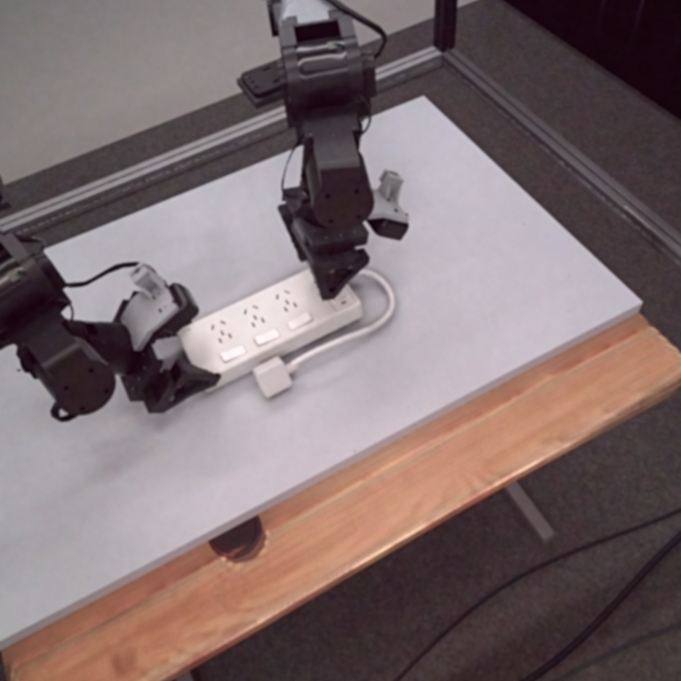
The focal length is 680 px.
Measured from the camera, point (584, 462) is 4ft away.
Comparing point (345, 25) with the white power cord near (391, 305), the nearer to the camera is point (345, 25).
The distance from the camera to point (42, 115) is 7ft.
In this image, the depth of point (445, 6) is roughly 7ft.
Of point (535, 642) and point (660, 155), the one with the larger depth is point (660, 155).
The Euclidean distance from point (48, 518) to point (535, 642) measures 3ft.
